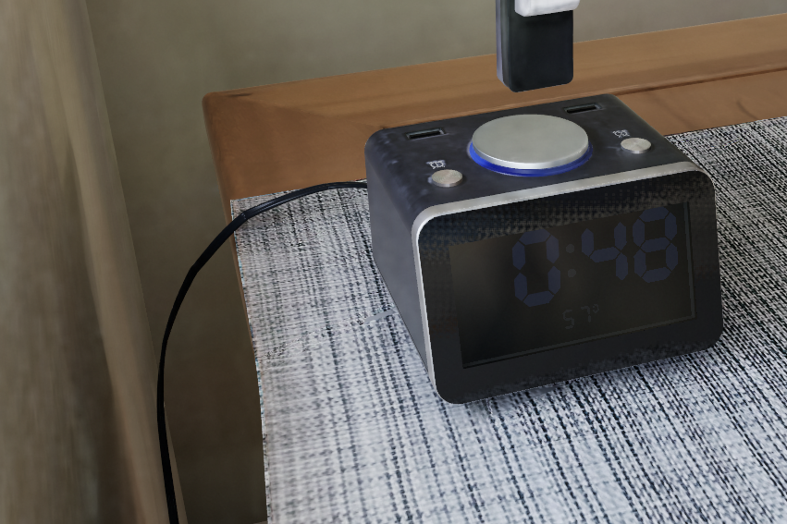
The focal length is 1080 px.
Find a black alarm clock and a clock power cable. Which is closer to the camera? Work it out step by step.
Black alarm clock: at (585, 255), depth ≈ 33.5 cm
Clock power cable: at (231, 225), depth ≈ 45.1 cm
Depths: 33.5 < 45.1
Closer: black alarm clock
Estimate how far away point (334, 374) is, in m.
0.36
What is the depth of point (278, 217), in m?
0.46
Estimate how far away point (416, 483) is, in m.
0.31
